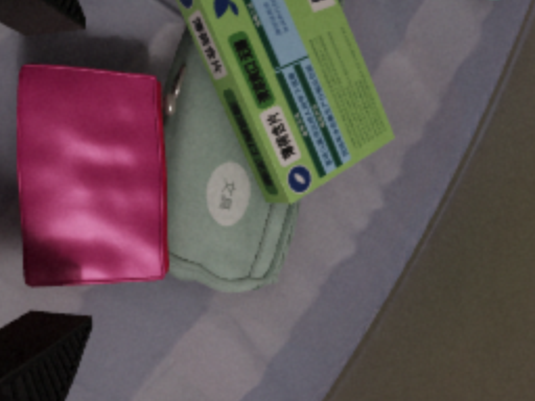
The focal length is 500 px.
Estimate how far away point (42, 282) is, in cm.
19.1
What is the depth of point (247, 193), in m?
0.247
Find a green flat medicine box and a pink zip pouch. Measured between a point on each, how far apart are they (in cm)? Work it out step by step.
Green flat medicine box: at (291, 130), depth ≈ 23.2 cm
Pink zip pouch: at (80, 234), depth ≈ 20.0 cm
Gap across the image ≈ 10.2 cm
Depth gap = 23.2 − 20.0 = 3.2 cm
Straight-line distance = √(gap across the image² + depth gap²) = √(10.2² + 3.2²) = 10.7 cm
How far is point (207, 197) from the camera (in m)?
0.235
